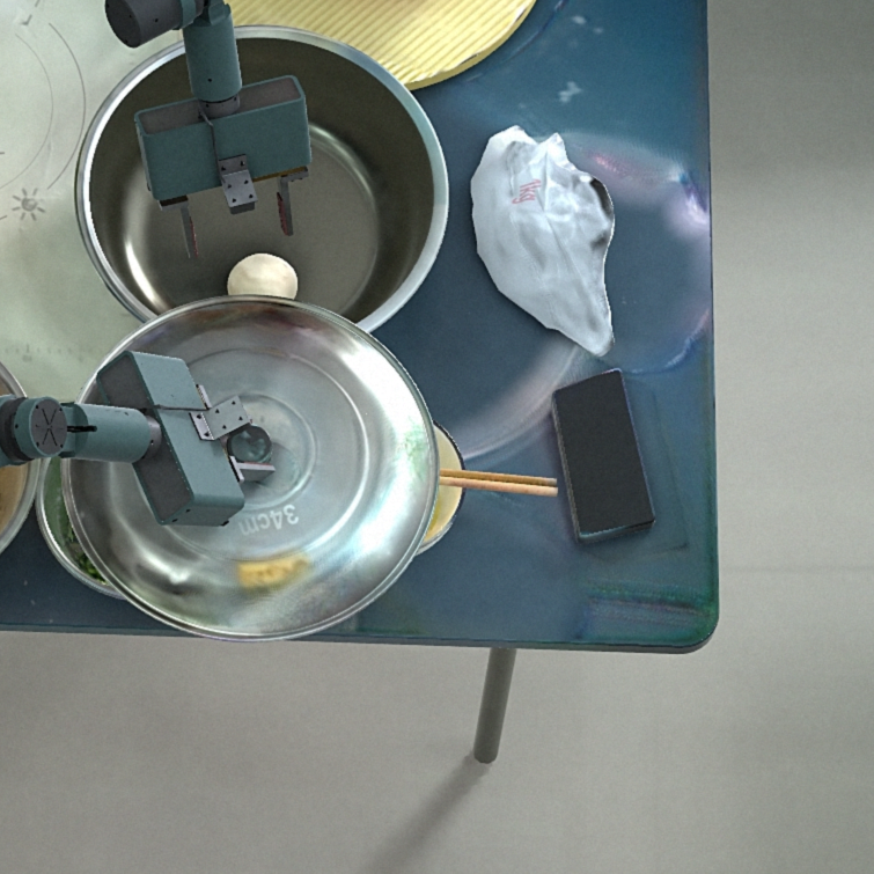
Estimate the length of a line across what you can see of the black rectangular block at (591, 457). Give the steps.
Actual size ≈ 7.3 cm
Edge pixels: (562, 465), (638, 447)
Size in the image = sqrt((638 - 562)^2 + (465 - 447)^2) = 78 px
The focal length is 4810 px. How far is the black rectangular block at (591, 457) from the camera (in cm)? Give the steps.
Distance from the camera = focal length * actual size / size in the image = 4810 * 7.3 / 78 = 450.2 cm
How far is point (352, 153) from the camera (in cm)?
458.6
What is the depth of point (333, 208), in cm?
456.8
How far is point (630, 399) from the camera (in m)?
4.499
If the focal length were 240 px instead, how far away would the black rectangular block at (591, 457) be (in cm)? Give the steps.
Distance from the camera = focal length * actual size / size in the image = 240 * 7.3 / 78 = 22.5 cm
